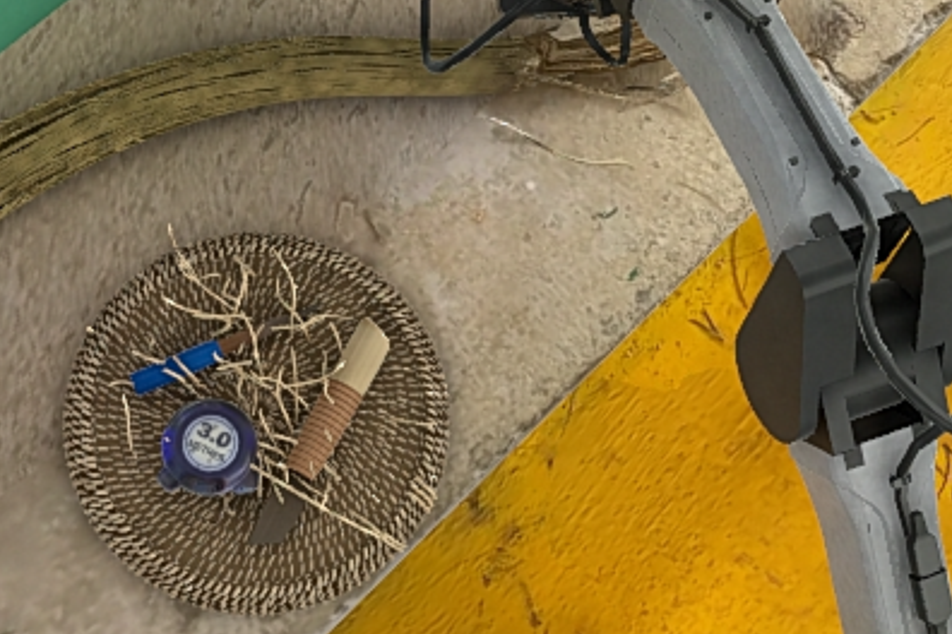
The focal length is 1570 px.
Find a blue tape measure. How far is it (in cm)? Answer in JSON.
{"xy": [224, 457], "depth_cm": 94.7}
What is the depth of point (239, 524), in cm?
96.7
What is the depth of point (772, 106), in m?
0.775
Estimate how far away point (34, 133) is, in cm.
103.0
